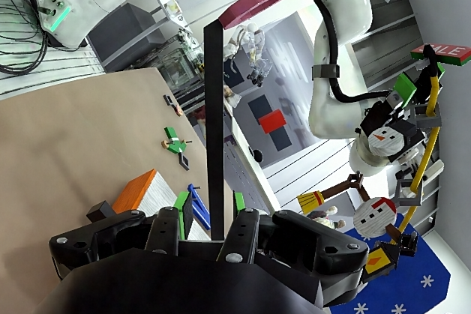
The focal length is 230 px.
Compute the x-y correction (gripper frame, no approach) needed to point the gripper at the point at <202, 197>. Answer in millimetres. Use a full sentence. The sideways and vertical offset from the gripper's axis to the point at <202, 197> is 49 mm to the left and 111 mm down.
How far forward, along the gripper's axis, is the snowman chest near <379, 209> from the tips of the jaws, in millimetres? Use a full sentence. The gripper's remaining advance to be level with the snowman chest near <379, 209> is 30 mm.
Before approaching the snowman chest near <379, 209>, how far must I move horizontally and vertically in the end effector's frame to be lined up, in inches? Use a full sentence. Aligning the claw with the snowman chest near <379, 209> in the gripper frame takes 6.9 in to the right and 1.0 in down.
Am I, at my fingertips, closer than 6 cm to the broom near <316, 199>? No.
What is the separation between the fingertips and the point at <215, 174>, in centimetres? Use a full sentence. The point at <215, 174> sits 2.5 cm from the gripper's fingertips.
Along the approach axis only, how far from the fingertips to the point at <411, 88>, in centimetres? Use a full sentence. The gripper's remaining advance to be level with the point at <411, 88> is 1.5 cm.
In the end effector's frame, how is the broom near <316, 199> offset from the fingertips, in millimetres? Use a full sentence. Using the gripper's own axes, the move from the fingertips to the broom near <316, 199> is 117 mm to the right, 24 mm down and 82 mm forward.
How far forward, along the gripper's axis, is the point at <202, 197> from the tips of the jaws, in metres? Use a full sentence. Counting only the direction the gripper points, the point at <202, 197> is ahead of the jaw tips by 0.380 m.
